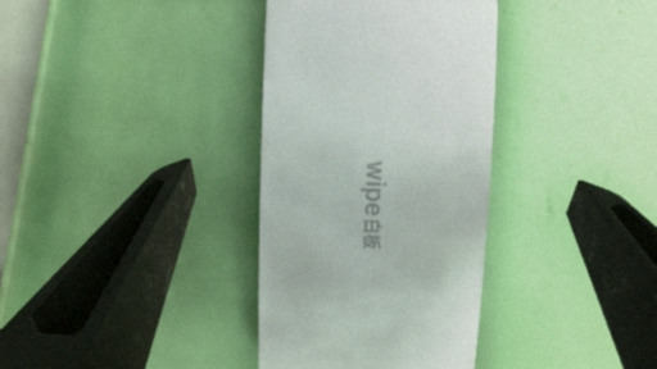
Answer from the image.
Measured from the camera, the spot at pixel (611, 55) is 16cm away.
Relative to the camera, the spot at pixel (344, 149) sits at a depth of 14cm.
The spot at pixel (185, 251) sits 17cm from the camera.
The distance from the camera to the spot at pixel (488, 290) is 17cm.
The range from the camera to the spot at pixel (515, 141) is 17cm.
Straight-line distance, the spot at pixel (185, 251) to the spot at pixel (611, 55): 14cm.
